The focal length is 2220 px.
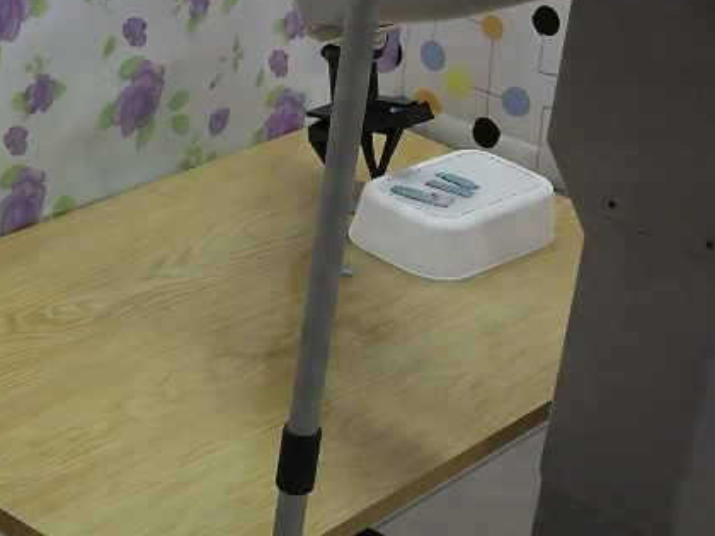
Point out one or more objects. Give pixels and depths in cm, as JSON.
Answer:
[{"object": "white storage bin", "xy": [421, 230], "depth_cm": 249.0}]

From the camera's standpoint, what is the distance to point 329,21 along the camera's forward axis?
81.59 inches

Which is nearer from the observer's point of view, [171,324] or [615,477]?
[615,477]

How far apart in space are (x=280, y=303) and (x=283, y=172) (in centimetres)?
35.3

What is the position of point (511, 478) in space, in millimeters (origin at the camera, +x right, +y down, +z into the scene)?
(250, 343, 3604)

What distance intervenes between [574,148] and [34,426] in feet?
1.878

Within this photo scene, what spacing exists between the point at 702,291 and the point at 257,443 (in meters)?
0.447

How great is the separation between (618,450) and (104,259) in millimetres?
635

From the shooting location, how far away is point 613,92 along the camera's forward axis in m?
2.027

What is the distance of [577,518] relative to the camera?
2.203m

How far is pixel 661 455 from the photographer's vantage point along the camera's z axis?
2.107 meters

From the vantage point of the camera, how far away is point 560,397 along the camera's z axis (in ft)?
7.091

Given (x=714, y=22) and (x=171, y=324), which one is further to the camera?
(x=171, y=324)

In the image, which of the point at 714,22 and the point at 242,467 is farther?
the point at 242,467

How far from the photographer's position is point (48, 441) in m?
2.078

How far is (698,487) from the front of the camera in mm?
2141

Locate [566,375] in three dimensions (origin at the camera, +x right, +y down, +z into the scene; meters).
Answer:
(0.202, 0.104, 2.150)

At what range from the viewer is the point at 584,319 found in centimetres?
211.8
